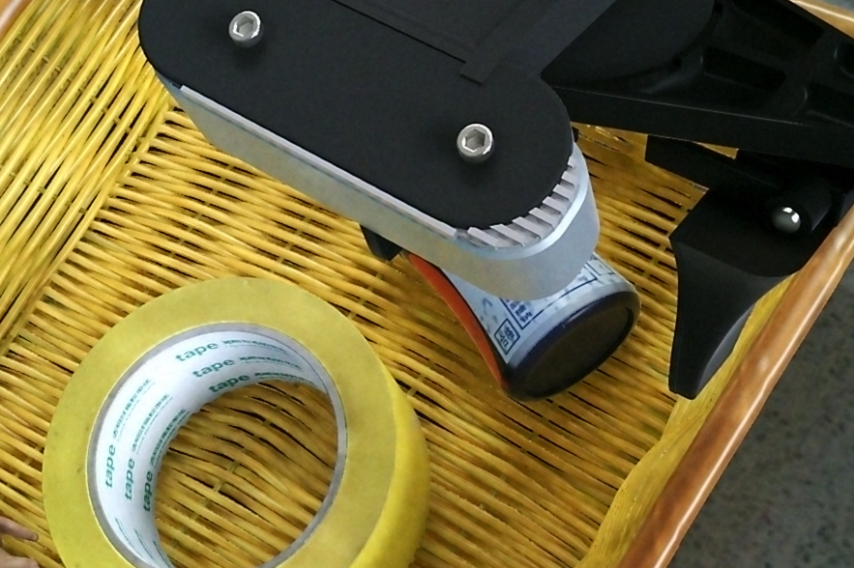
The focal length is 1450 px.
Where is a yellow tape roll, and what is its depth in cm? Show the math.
Position in the image: (390, 507)
Opposite edges: (67, 383), (413, 556)
Apparent span = √((413 - 67)² + (556 - 383)²) = 387 px
True span ≈ 11.6 cm
Distance from the camera = focal length · true span / apparent span = 1450 · 11.6 / 387 = 43.5 cm
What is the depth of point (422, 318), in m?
0.464
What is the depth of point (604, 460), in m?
0.430
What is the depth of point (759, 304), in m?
0.409
